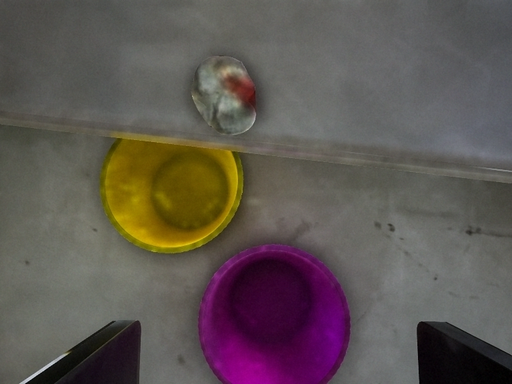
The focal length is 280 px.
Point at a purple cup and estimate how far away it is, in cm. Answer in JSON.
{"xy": [279, 300], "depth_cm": 13.9}
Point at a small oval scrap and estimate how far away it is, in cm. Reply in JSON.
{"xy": [234, 86], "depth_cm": 7.6}
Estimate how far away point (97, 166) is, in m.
0.15
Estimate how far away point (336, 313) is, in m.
0.12
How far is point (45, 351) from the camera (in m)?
0.14
